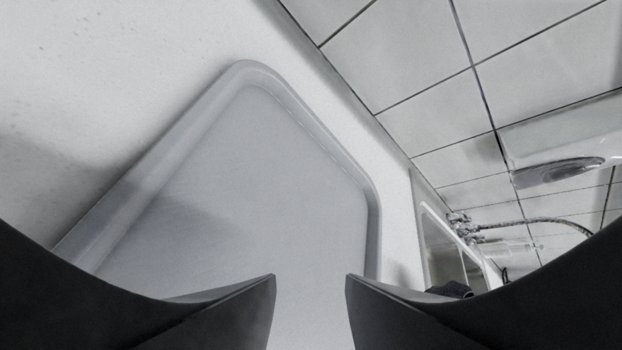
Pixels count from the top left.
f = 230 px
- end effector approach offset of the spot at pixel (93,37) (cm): 10.8
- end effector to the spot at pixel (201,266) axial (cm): 4.8
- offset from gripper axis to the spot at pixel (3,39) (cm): 17.2 to the left and 10.6 up
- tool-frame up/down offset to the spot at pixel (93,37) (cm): 11.3 up
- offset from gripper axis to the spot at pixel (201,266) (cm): 7.9 to the left and 3.9 down
